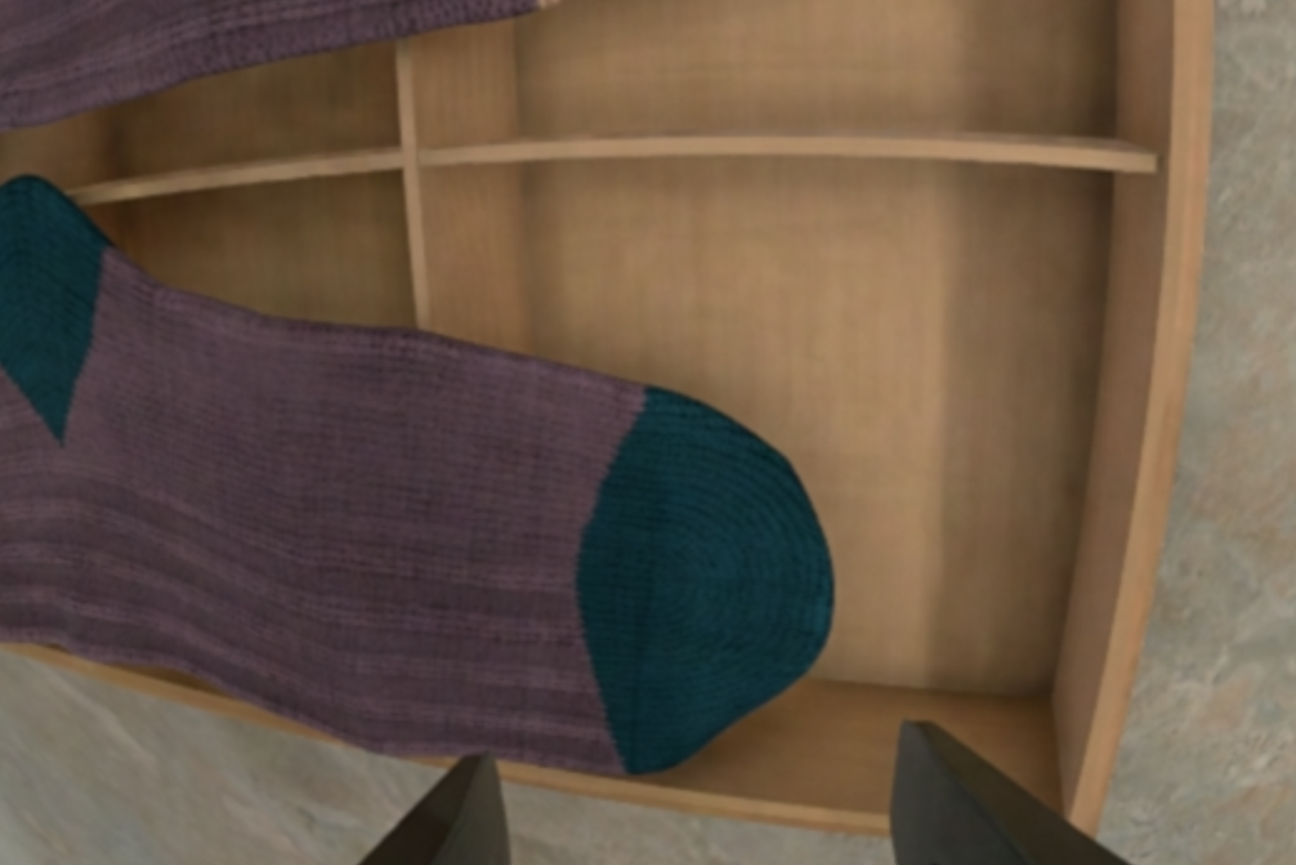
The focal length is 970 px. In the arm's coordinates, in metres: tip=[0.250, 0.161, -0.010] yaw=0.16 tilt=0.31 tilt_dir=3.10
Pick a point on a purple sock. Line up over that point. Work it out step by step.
Purple sock: at (584, 616)
Spot straight below the gripper: (799, 523)
Offset right in the picture ≈ -0.034 m
Offset up in the picture ≈ -0.016 m
Picture right, in the arm's axes = (cos(yaw), sin(yaw)) = (cos(0.16), sin(0.16)) = (0.987, 0.159)
Picture up, in the arm's axes = (-sin(yaw), cos(yaw)) = (-0.159, 0.987)
Move = offset right × picture right + offset up × picture up = -0.034 × (0.987, 0.159) + (-0.016) × (-0.159, 0.987) = (-0.031, -0.021) m
Goal = tip + move = (0.250, 0.161) + (-0.031, -0.021) = (0.219, 0.140) m
Distance to move = √((-0.031)² + (-0.021)²) = 0.037 m
Already lined up (within 0.02 m)? 0.037 ≥ 0.02, so no
